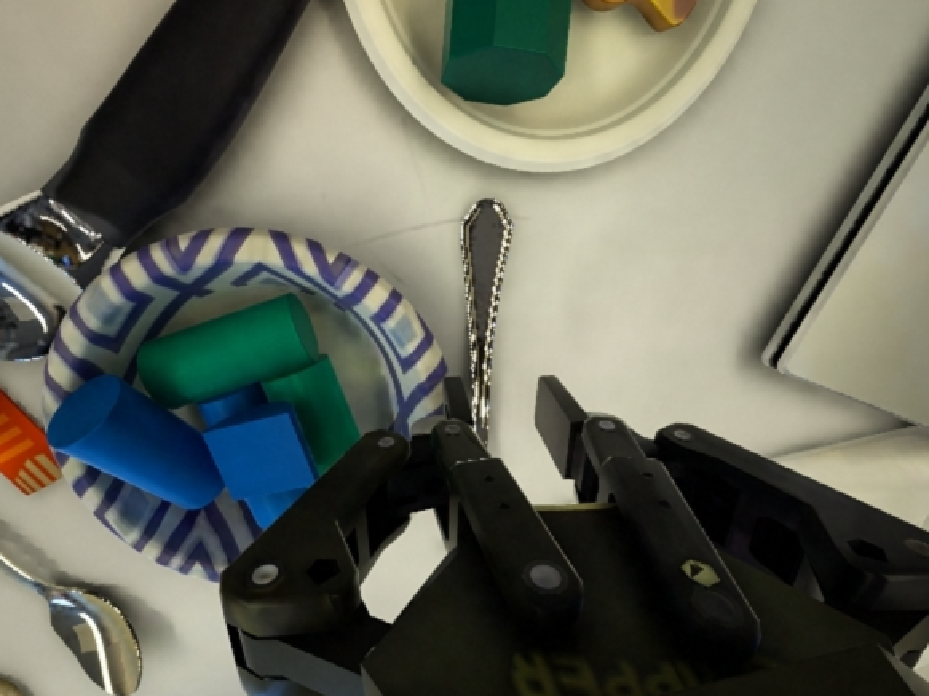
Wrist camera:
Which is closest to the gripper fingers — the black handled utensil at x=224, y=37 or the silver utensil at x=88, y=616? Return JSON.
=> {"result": "black handled utensil"}
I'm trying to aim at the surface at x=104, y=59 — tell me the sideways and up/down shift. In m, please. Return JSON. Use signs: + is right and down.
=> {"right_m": -0.138, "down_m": -0.117}
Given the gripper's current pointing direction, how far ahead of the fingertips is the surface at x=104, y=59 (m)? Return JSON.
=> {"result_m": 0.034}
